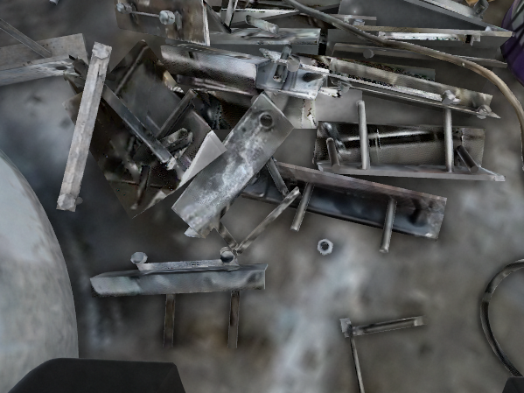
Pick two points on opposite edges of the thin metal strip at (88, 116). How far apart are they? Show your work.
Real span ≈ 14.5 cm
Edges: (67, 210), (105, 45)
Span in pixels = sqrt((105 - 67)^2 + (210 - 45)^2) = 169 px
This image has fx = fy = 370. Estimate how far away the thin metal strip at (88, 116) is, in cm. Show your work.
Distance from the camera = focal length * real span / span in pixels = 370 * 14.5 / 169 = 31.7 cm
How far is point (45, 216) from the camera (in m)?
0.327
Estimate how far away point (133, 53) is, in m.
0.355
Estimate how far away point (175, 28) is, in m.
0.346
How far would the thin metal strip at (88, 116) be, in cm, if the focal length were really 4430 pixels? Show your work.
Distance from the camera = focal length * real span / span in pixels = 4430 * 14.5 / 169 = 380.1 cm
